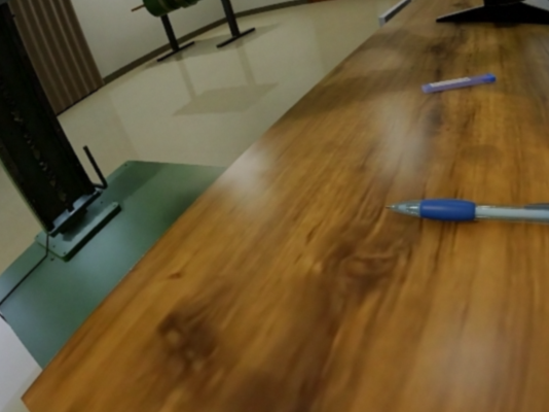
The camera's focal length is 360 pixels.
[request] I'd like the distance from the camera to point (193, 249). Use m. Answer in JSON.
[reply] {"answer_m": 0.218}
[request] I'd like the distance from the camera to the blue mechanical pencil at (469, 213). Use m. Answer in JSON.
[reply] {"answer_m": 0.164}
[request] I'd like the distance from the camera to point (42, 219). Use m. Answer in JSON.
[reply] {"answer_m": 0.610}
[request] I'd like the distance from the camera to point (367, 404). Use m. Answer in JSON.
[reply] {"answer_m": 0.117}
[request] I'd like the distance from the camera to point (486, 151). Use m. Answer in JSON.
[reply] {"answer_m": 0.212}
